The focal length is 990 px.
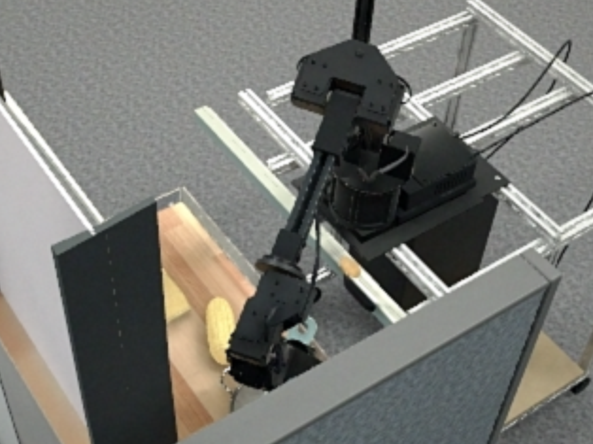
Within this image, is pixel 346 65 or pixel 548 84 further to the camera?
pixel 548 84

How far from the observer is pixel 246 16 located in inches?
102.66

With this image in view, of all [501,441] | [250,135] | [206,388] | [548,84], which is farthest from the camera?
[548,84]

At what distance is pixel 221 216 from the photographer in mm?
2115

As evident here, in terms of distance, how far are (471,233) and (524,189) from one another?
480 millimetres

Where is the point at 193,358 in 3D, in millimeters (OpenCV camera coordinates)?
(-119, 157, 1141)

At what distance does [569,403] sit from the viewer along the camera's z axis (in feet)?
6.031

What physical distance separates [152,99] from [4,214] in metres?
1.424

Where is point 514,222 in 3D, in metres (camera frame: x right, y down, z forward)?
(0.472, 0.000, 2.148)

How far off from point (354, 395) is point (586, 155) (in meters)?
1.618

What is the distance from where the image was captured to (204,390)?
111.2 centimetres

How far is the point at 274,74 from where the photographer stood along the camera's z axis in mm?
2449

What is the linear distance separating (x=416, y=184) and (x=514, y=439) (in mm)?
718

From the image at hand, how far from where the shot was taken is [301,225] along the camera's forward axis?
35.97 inches

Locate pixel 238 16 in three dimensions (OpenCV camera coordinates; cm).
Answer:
(-15.1, -53.9, 260.6)

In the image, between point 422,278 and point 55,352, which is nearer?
point 55,352

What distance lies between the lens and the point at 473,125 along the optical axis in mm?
2357

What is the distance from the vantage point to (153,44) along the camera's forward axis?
250.6 cm

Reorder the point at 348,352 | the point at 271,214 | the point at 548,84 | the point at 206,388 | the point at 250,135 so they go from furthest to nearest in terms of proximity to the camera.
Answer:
the point at 548,84 > the point at 250,135 > the point at 271,214 > the point at 206,388 > the point at 348,352

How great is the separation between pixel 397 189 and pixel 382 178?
25mm

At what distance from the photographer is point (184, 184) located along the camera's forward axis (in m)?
2.175

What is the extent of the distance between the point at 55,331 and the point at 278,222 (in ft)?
3.751

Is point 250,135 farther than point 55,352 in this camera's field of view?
Yes
